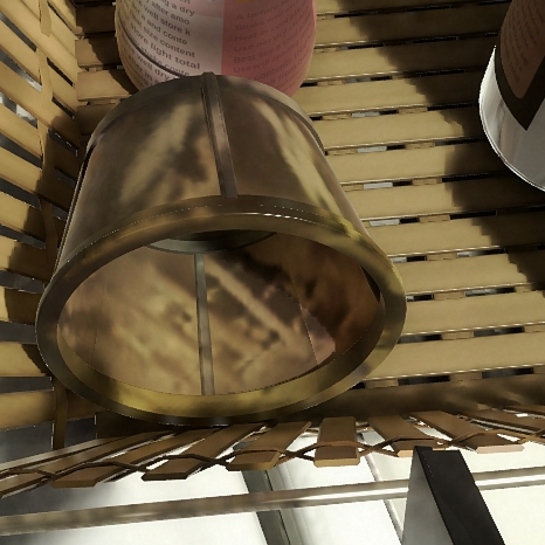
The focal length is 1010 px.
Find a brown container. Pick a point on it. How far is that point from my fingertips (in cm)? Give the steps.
Where the fingertips would meet: at (123, 454), depth ≈ 16.0 cm
Brown container: at (195, 212), depth ≈ 21.7 cm
Ahead = object depth − fingertip depth = 21.7 − 16.0 = 5.7 cm
Right of the fingertips ≈ 1.3 cm
Down from the fingertips ≈ -4.6 cm
Straight-line distance = √(ahead² + right² + down²) = √(5.7² + 1.3² + (-4.6)²) = 7.4 cm
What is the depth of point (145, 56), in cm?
30.8
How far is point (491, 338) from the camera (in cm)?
30.4
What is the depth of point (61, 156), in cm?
31.8
